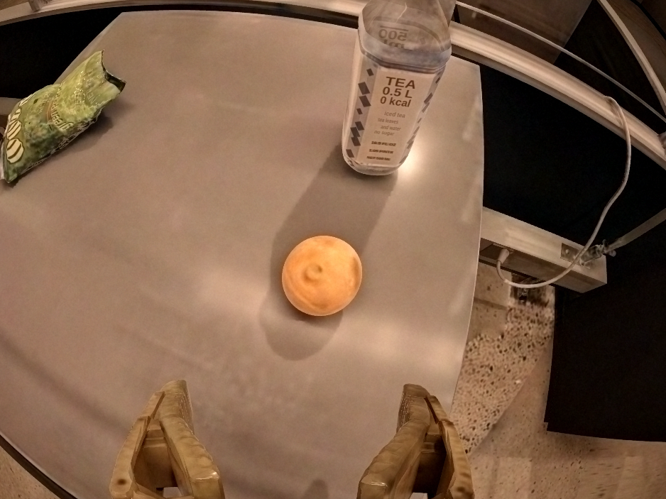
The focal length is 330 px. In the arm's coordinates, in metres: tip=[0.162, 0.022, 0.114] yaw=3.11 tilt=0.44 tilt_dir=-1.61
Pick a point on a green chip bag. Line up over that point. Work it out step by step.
Green chip bag: pixel (88, 82)
Spot straight below the gripper: (297, 389)
Gap right in the picture ~ -0.251 m
Gap up in the picture ~ 0.304 m
Picture right, in the arm's axes = (cos(yaw), sin(yaw)) = (cos(3.11), sin(3.11)) = (-1.000, 0.032)
Picture up, in the arm's axes = (-sin(yaw), cos(yaw)) = (-0.032, -1.000)
Move = gap right * picture right + gap up * picture up = -0.251 * (-1.000, 0.032) + 0.304 * (-0.032, -1.000) = (0.241, -0.312) m
New position = tip + move = (0.162, 0.022) + (0.241, -0.312) = (0.403, -0.290) m
Length of the move = sqrt(0.241**2 + (-0.312)**2) = 0.394 m
Lined up before moving (within 0.02 m)? 0.394 >= 0.02, so no
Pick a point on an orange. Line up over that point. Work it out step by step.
Orange: pixel (309, 275)
Spot straight below the gripper: (297, 389)
Gap right in the picture ~ 0.008 m
Gap up in the picture ~ 0.076 m
Picture right, in the arm's axes = (cos(yaw), sin(yaw)) = (cos(3.11), sin(3.11)) = (-1.000, 0.032)
Picture up, in the arm's axes = (-sin(yaw), cos(yaw)) = (-0.032, -1.000)
Move = gap right * picture right + gap up * picture up = 0.008 * (-1.000, 0.032) + 0.076 * (-0.032, -1.000) = (-0.010, -0.076) m
New position = tip + move = (0.162, 0.022) + (-0.010, -0.076) = (0.152, -0.054) m
Length of the move = sqrt((-0.010)**2 + (-0.076)**2) = 0.077 m
Lined up before moving (within 0.02 m)? 0.077 >= 0.02, so no
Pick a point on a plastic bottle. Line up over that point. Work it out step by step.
Plastic bottle: pixel (383, 68)
Spot straight below the gripper: (297, 389)
Gap right in the picture ~ 0.054 m
Gap up in the picture ~ 0.185 m
Picture right, in the arm's axes = (cos(yaw), sin(yaw)) = (cos(3.11), sin(3.11)) = (-1.000, 0.032)
Picture up, in the arm's axes = (-sin(yaw), cos(yaw)) = (-0.032, -1.000)
Move = gap right * picture right + gap up * picture up = 0.054 * (-1.000, 0.032) + 0.185 * (-0.032, -1.000) = (-0.060, -0.183) m
New position = tip + move = (0.162, 0.022) + (-0.060, -0.183) = (0.102, -0.161) m
Length of the move = sqrt((-0.060)**2 + (-0.183)**2) = 0.193 m
Lined up before moving (within 0.02 m)? 0.193 >= 0.02, so no
